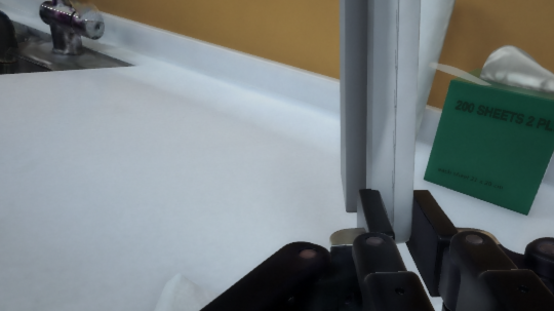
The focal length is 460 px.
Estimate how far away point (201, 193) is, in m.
0.407
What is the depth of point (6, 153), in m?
0.418
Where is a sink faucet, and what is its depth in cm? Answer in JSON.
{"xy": [91, 22], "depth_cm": 81.4}
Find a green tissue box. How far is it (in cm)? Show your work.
Pixel: (485, 128)
Edge pixels: (463, 193), (514, 46)
Apparent size = √((514 - 463)² + (193 - 46)²) = 156 px
Real size ≈ 15.6 cm
Depth = focal length × real size / apparent size = 460 × 15.6 / 156 = 46.0 cm
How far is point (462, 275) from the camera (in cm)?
11.8
